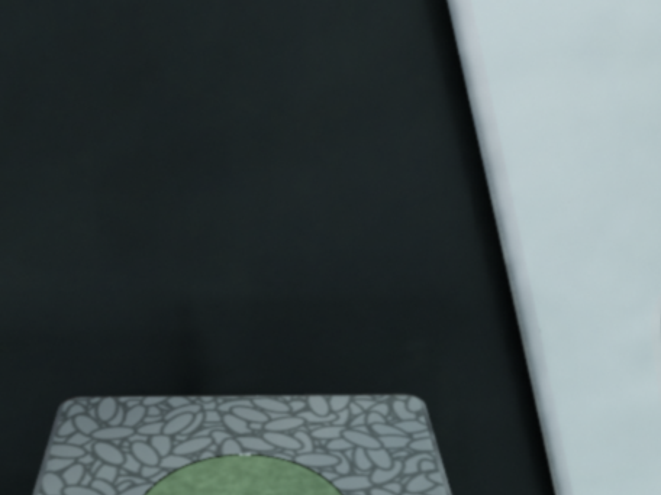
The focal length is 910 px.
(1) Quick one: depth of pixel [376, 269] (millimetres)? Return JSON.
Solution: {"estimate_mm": 142}
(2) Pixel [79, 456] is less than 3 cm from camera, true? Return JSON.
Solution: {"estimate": false}
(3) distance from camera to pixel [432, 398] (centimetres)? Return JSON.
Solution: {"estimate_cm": 15.4}
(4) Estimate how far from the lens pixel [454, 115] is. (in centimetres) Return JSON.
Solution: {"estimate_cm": 13.2}
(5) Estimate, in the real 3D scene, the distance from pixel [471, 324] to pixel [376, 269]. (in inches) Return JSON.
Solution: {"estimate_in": 0.7}
